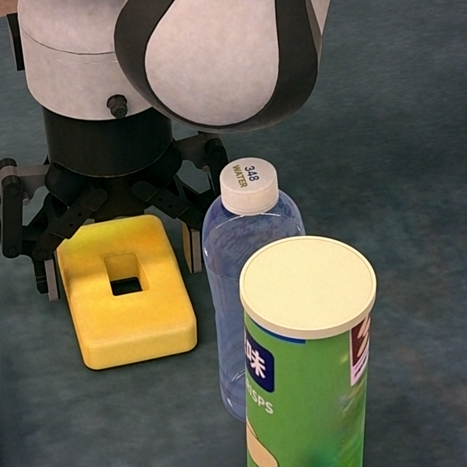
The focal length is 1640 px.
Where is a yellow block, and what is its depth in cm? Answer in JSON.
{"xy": [157, 320], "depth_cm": 102.1}
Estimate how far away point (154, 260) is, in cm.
106.2
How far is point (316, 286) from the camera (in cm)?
82.5
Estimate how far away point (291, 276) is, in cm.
83.1
